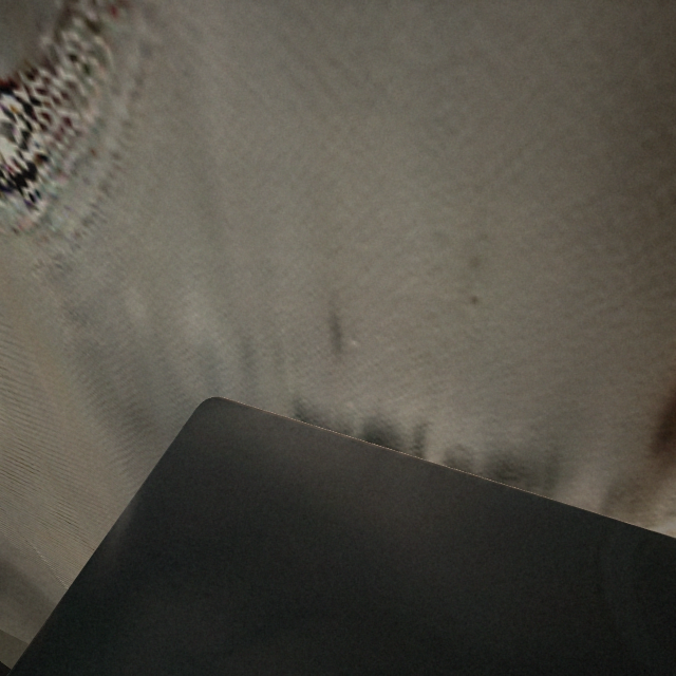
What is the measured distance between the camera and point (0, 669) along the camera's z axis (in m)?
0.632

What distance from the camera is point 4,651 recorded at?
2.519 feet

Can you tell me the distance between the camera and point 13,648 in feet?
2.527

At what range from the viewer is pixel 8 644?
0.773m

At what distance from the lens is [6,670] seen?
0.650 meters

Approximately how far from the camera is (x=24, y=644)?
0.773 metres
